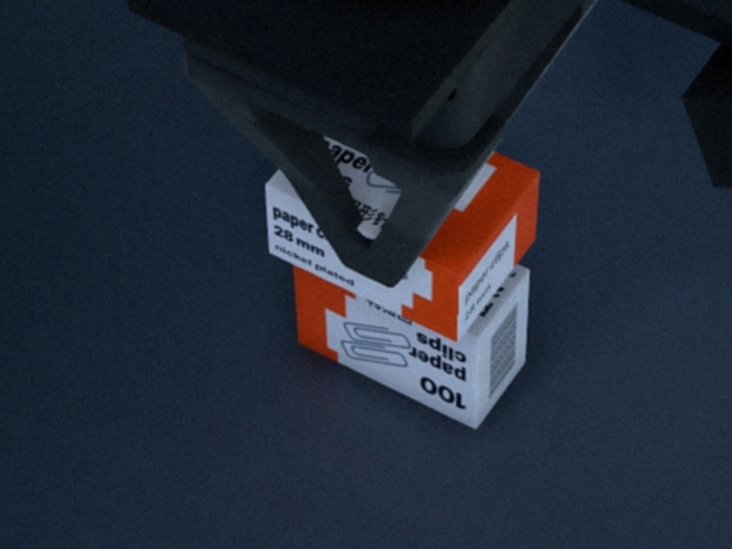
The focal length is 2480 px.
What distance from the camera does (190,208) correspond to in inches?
25.49

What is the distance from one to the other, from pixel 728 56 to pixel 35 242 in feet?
0.774

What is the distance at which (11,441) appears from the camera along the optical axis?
1.975 ft

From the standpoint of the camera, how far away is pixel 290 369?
614 millimetres

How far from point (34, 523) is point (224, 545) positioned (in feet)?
0.149

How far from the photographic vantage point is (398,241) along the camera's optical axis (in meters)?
0.542

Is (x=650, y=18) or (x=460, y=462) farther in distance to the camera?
(x=650, y=18)

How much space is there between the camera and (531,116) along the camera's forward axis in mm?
666

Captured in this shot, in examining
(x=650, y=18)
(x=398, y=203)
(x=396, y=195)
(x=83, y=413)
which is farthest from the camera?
(x=650, y=18)

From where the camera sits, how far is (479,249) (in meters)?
0.552

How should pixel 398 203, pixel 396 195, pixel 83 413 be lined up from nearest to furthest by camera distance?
1. pixel 398 203
2. pixel 396 195
3. pixel 83 413

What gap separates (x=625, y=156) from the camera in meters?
0.656

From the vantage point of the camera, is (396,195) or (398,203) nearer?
(398,203)

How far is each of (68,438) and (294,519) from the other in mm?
60

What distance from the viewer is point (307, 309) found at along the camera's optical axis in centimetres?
60.4

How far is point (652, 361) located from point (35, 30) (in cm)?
20.1

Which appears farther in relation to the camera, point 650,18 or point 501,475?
point 650,18

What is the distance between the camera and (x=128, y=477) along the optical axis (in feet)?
1.950

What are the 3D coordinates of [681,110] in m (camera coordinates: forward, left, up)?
(0.666, -0.085, 0.044)

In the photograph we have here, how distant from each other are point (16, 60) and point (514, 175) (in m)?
0.178

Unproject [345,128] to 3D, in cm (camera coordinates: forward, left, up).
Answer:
(49.7, 0.4, 2.9)

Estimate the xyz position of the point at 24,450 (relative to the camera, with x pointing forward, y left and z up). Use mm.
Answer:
(600, 82, -42)

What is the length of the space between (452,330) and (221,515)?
0.242 ft
